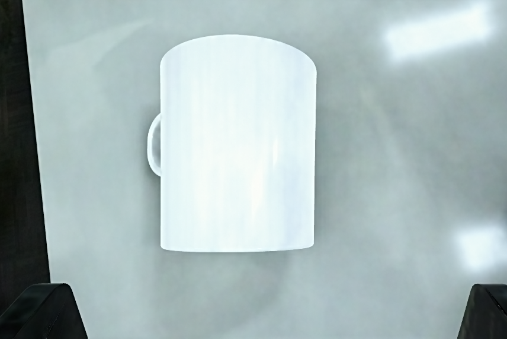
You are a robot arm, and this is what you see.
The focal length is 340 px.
[request] relative position of the white cup seen at column 215, row 139 wrt fingertips in gripper coords
Answer in a sentence.
[reply] I'd say 2.1 centimeters left, 2.2 centimeters up and 4.6 centimeters forward.
[request] How far forward must the end effector still travel before its fingertips draw even with point column 119, row 79? Tell me briefly.
[reply] Point column 119, row 79: 14.2 centimeters.
[request] I need to know which of point column 285, row 330 and point column 334, row 110 is closer to the gripper fingertips. Answer in a sentence.
[reply] My pick is point column 285, row 330.
[request] In the wrist camera image, does the gripper need to move up or down to point straight at point column 119, row 79? Tell me briefly.
[reply] Up, in its own frame.
[request] Does the end effector need a leftward or rightward shift to align with point column 119, row 79? Tell me briefly.
[reply] Easy: left.
